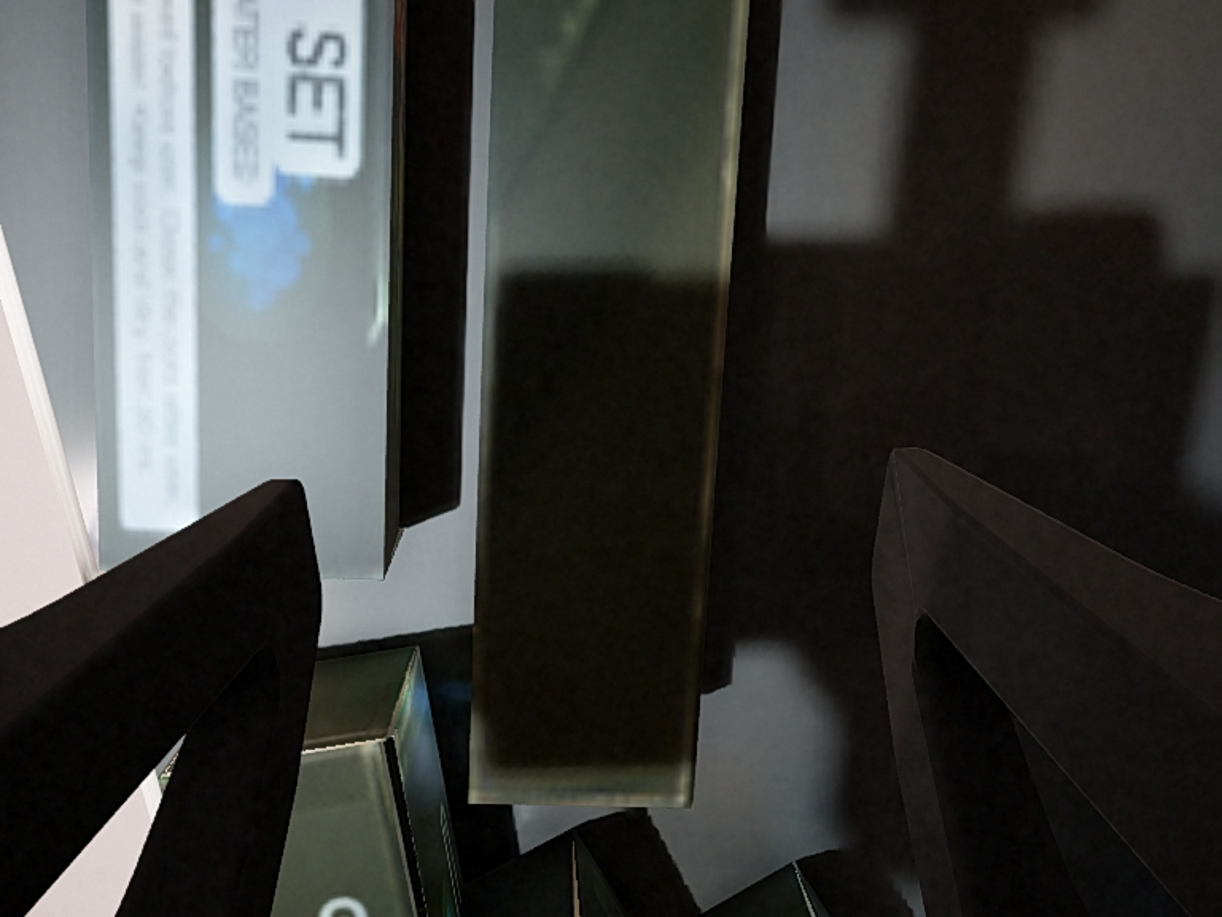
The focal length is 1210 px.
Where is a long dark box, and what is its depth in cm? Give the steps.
Position in the image: (622, 729)
Edge pixels: (480, 397), (720, 405)
Span in pixels = √((720 − 480)² + (405 − 397)²) = 240 px
Real span ≈ 3.5 cm
Distance = focal length × real span ÷ span in pixels = 1210 × 3.5 ÷ 240 = 17.6 cm
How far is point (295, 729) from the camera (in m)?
0.10
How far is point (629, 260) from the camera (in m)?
0.17
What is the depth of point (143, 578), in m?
0.08
